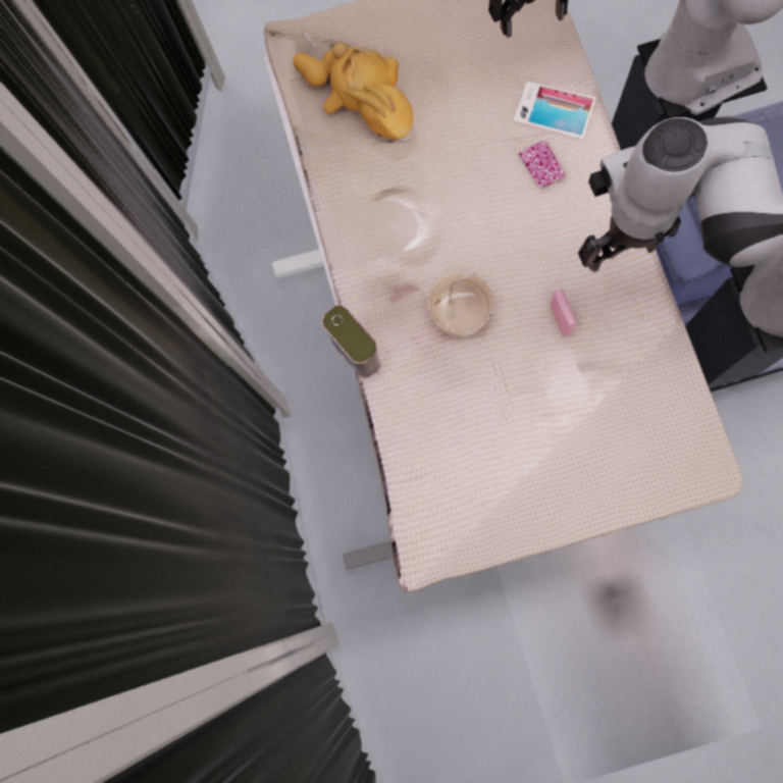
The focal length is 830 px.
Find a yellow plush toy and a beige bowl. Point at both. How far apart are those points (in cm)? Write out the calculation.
Yellow plush toy: at (386, 114), depth ≈ 157.3 cm
Beige bowl: at (455, 301), depth ≈ 156.1 cm
Gap in the image plane ≈ 37.9 cm
Depth gap = 157.3 − 156.1 = 1.2 cm
Distance = √(gap in the image plane² + depth gap²) = √(37.9² + 1.2²) = 37.9 cm
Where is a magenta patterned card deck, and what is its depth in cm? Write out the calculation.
Position in the image: (539, 163)
Edge pixels: (533, 145), (553, 182)
Size in pixels = √((553 − 533)² + (182 − 145)²) = 42 px
True size ≈ 8.7 cm
Distance from the camera = focal length × true size / size in pixels = 830 × 8.7 / 42 = 171.9 cm
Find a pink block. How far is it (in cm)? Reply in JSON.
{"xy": [559, 306], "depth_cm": 148.9}
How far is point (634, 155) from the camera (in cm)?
100.6
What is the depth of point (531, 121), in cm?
164.1
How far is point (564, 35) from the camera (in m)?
1.685
